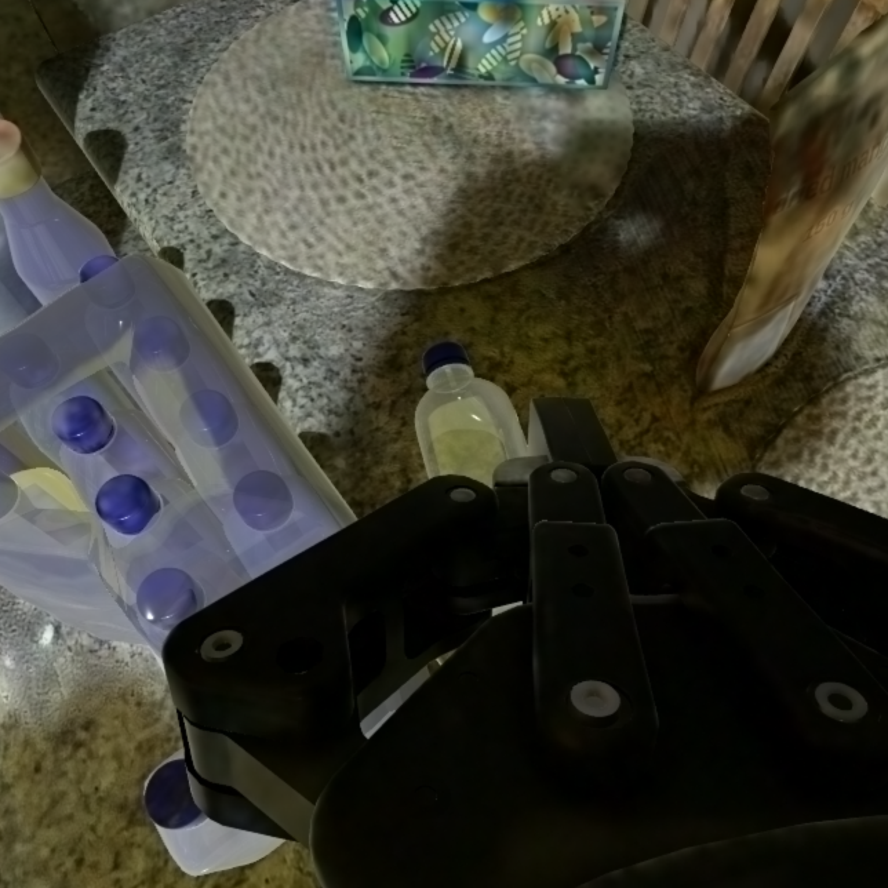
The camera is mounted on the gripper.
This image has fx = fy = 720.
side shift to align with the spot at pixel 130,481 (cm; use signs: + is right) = -19.6
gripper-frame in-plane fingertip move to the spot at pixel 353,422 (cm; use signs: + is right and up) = (-8.2, -12.5)
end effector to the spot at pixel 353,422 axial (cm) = 29.3
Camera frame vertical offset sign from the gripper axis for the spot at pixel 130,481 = down
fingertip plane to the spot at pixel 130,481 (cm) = 19.7
